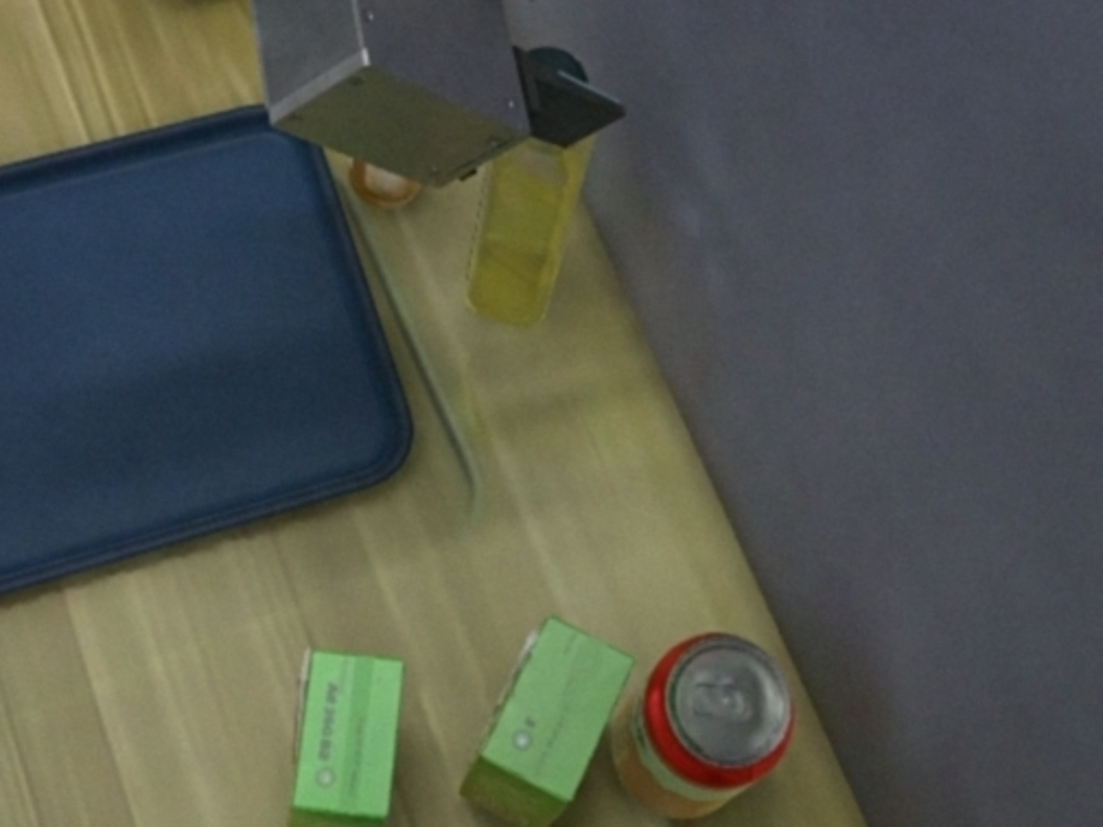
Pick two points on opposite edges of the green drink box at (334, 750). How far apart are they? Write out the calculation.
Physical span ≈ 4.1 cm
Edge pixels: (293, 746), (393, 757)
Apparent span = √((393 − 293)² + (757 − 746)²) = 101 px
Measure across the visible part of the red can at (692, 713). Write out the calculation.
Physical span ≈ 5.9 cm
Edge pixels: (656, 663), (746, 788)
Apparent span = √((746 − 656)² + (788 − 663)²) = 154 px
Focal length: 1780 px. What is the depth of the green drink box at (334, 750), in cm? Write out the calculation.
Depth = focal length × physical span / apparent span = 1780 × 4.1 / 101 = 72.3 cm
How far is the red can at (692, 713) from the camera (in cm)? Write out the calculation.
Depth = focal length × physical span / apparent span = 1780 × 5.9 / 154 = 68.2 cm
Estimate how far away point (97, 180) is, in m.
0.905
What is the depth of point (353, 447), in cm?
85.2
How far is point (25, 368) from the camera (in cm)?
85.9
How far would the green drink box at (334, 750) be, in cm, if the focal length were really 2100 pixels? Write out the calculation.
Depth = focal length × physical span / apparent span = 2100 × 4.1 / 101 = 85.2 cm
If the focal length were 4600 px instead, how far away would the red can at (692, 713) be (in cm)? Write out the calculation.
Depth = focal length × physical span / apparent span = 4600 × 5.9 / 154 = 176.2 cm
